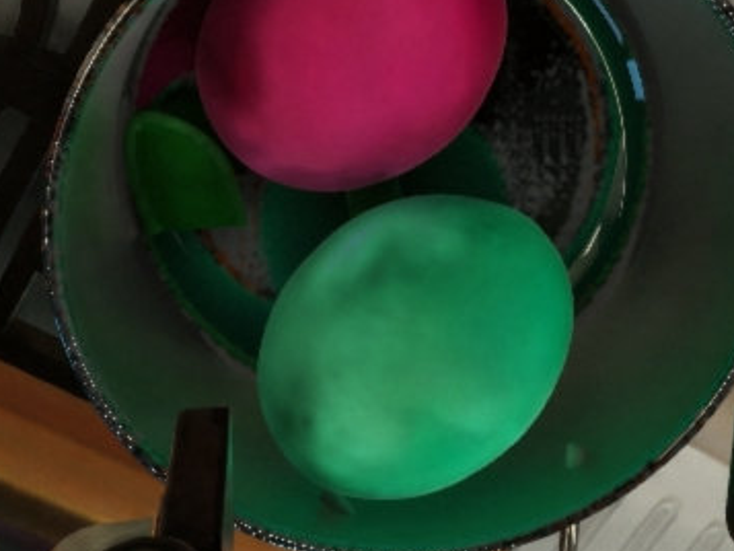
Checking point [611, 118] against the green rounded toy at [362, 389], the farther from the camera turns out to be point [611, 118].
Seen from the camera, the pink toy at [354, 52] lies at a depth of 20.1 cm.
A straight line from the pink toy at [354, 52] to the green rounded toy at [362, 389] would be 6.0 cm long.
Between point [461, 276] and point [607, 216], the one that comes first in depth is point [461, 276].
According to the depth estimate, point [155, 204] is 23.4 cm from the camera.
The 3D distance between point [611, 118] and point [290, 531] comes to 11.4 cm.
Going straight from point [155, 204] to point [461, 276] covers 7.0 cm.
